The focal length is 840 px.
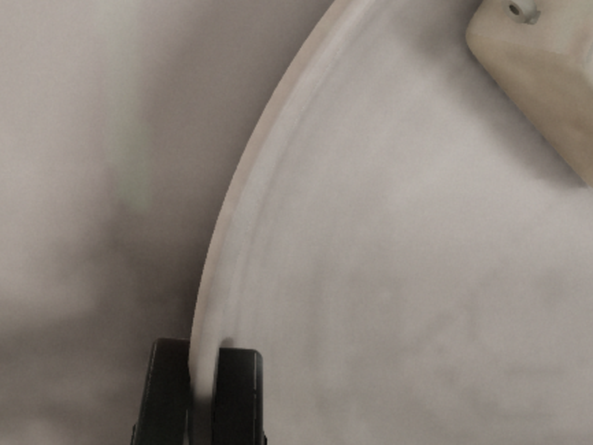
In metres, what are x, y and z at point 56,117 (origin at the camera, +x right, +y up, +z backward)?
(-0.039, 0.017, -0.134)

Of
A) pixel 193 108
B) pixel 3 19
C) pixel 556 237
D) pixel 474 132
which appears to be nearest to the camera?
pixel 3 19

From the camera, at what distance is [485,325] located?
19.0 cm

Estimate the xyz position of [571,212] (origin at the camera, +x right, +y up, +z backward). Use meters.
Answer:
(0.060, 0.002, -0.190)

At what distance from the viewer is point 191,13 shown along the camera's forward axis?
138 mm

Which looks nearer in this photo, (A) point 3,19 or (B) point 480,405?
(A) point 3,19

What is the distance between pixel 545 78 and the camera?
0.142 m

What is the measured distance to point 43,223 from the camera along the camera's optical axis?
0.140 metres

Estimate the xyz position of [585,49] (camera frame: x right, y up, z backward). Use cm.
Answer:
(4.3, 2.6, -12.9)

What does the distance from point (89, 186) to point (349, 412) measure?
2.97 inches

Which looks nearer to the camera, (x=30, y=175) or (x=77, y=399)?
(x=30, y=175)

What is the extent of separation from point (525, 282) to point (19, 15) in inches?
4.79

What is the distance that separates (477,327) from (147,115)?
90 millimetres

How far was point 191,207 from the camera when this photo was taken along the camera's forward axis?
0.499 ft

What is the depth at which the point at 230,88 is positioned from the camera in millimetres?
147

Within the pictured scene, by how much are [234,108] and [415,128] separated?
3.6cm

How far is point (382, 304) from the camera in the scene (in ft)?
0.570

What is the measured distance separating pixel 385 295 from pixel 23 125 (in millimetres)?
80

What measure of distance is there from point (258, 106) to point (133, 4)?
0.029 metres

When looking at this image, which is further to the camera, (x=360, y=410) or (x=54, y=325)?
(x=360, y=410)

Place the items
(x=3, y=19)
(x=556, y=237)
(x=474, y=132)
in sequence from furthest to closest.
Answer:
(x=556, y=237) > (x=474, y=132) > (x=3, y=19)

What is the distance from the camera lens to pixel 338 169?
6.13 inches

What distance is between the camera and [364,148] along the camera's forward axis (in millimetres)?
157
